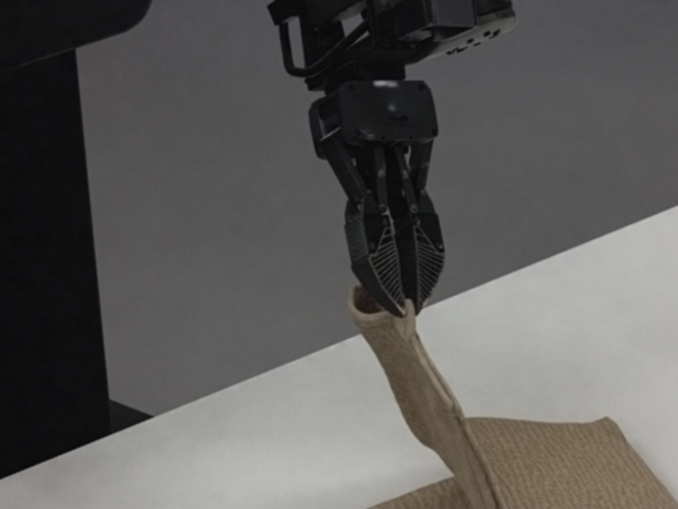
(1) What's farther from the viewpoint: point (349, 280) or point (27, 320)?
Solution: point (349, 280)
(2) Looking at this photo, would you say point (274, 309) is nearer to the camera than point (494, 370)? Return a boolean.
Solution: false
(3) From the camera's point of view, is point (382, 289) or point (280, 371) farther away?
Solution: point (280, 371)
(4) distance camera point (579, 331)
Give it in feet. Leave out the unit.
Solution: 10.4
(5) What is the distance between point (494, 370) and point (349, 280), measured point to point? Give it in feet. Leave out the unit.
Solution: 4.8
(6) Measure point (579, 331) to point (382, 289), straight line. Give it in feet. Leave out the unit.
Solution: 1.7
(7) Please give distance of point (27, 320) from point (274, 309). Give it in feet. Leave out the unit.
Solution: 3.5
